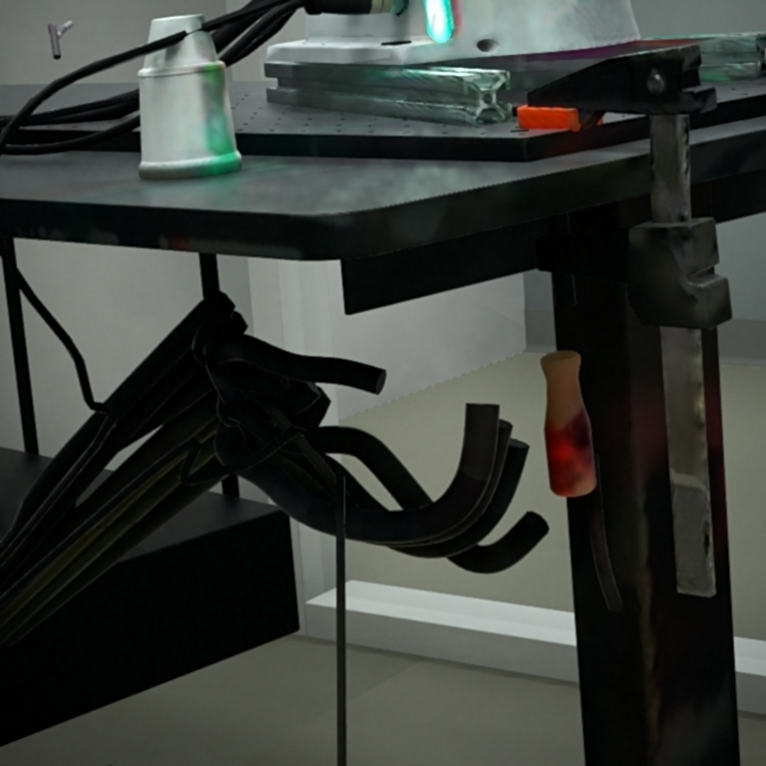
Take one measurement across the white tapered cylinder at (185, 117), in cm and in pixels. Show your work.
True span ~ 7.8 cm
Edges: (176, 17), (191, 177)
Apparent span = sqrt((191 - 176)**2 + (177 - 17)**2) = 161 px
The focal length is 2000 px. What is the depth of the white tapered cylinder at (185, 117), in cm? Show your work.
Depth = focal length * true span / apparent span = 2000 * 7.8 / 161 = 96.9 cm
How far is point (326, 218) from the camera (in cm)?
79.8
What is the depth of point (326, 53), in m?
1.123
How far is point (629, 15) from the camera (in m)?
1.107
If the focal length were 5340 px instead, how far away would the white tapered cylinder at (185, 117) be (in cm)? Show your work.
Depth = focal length * true span / apparent span = 5340 * 7.8 / 161 = 258.7 cm
